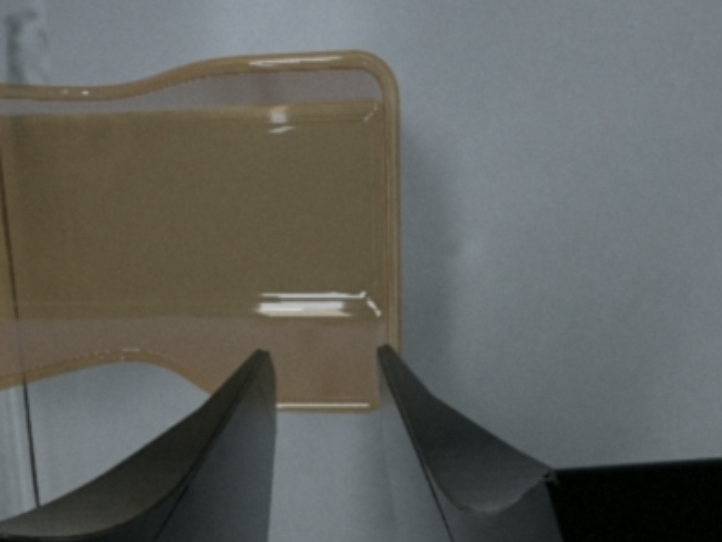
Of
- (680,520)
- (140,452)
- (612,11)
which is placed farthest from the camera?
(612,11)

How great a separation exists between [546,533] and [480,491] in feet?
0.112

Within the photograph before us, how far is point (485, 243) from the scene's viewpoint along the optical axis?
0.217 metres

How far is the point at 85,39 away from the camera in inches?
8.51

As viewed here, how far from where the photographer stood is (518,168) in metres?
0.211

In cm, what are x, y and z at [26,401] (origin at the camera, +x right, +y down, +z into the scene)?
(-12.6, 4.9, 24.6)

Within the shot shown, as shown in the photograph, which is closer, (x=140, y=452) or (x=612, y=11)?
(x=140, y=452)

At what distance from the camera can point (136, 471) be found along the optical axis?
0.274 ft

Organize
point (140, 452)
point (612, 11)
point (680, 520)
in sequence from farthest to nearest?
1. point (612, 11)
2. point (140, 452)
3. point (680, 520)

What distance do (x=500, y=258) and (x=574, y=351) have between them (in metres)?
0.040

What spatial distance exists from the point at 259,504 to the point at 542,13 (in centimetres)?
15.9

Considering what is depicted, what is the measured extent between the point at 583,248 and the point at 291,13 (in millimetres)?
115

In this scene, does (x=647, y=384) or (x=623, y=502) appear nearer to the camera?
(x=623, y=502)

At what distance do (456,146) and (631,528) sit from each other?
0.619ft

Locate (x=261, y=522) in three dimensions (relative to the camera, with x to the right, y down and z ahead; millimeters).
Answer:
(-19, 48, 123)

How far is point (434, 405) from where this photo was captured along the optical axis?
10.2 cm

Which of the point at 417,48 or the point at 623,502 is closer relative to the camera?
the point at 623,502

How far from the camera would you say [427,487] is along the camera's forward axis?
0.078m

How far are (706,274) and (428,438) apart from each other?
15.9cm

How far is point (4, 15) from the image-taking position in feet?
0.712

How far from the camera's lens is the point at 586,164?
209mm

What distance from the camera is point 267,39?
21.1 centimetres

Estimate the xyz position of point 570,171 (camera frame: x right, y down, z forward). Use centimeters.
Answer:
(6.4, -3.0, 21.0)
